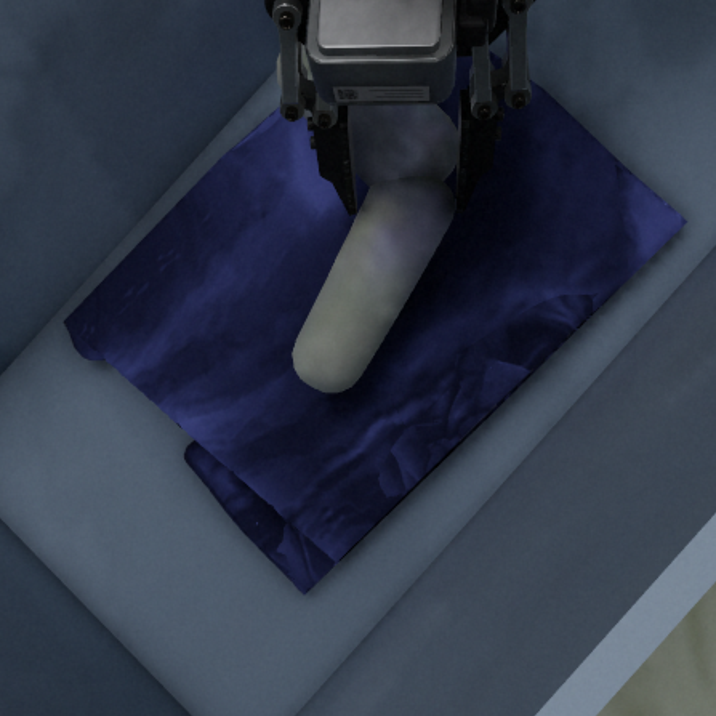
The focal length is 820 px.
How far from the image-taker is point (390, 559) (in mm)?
434

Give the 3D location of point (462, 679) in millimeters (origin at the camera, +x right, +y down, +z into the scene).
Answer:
(22, 67, 166)

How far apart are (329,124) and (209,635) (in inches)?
10.75

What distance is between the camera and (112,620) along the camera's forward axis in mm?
440

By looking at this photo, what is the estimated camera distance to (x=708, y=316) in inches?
10.77

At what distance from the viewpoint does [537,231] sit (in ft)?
1.46

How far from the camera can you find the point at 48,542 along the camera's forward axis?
1.490ft

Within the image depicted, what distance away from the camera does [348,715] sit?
10.27 inches

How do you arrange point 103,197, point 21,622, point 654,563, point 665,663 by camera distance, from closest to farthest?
point 654,563 → point 21,622 → point 665,663 → point 103,197

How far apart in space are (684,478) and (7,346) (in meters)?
0.42

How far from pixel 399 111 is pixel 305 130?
10.5 centimetres

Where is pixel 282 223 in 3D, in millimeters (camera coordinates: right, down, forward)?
(-42, -73, 455)

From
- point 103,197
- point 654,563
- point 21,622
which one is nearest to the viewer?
point 654,563

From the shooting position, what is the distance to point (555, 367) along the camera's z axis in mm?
451

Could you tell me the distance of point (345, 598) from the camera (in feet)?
1.42

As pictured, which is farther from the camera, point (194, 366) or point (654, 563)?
point (194, 366)

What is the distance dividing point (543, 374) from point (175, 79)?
0.25 meters

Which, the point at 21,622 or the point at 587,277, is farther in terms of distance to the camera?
the point at 587,277

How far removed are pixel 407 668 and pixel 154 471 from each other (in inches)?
10.28

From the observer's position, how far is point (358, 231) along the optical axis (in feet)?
1.25

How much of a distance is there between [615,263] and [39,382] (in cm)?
33.2

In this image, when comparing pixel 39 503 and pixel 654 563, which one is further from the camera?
pixel 39 503

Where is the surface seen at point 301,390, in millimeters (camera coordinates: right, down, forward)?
(-30, 18, 433)
